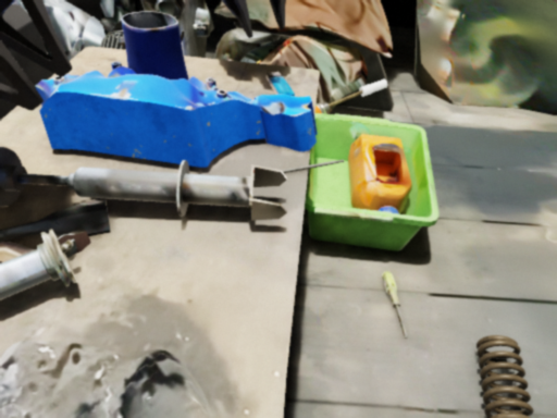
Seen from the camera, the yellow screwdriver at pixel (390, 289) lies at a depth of 58.6 centimeters.
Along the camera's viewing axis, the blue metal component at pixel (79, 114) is 42.5 centimeters out.
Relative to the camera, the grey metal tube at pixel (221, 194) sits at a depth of 37.2 centimeters.
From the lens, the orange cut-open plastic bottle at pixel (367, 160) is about 70.6 centimeters away.
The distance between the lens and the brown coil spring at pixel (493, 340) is 50.1 centimeters.
